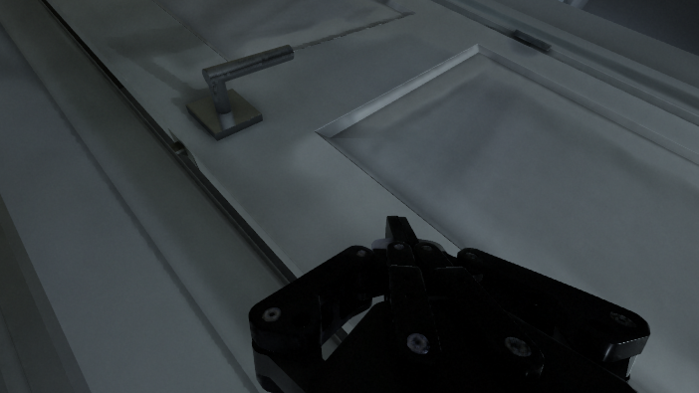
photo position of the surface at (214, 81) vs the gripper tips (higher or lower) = Higher.
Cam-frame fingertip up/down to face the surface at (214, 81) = Up.
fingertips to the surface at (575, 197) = 32.5 cm.
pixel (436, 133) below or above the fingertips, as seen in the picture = Above.
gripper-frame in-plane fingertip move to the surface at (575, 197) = Right 27.2 cm; down 3.7 cm.
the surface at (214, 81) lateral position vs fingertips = Left 17.4 cm.
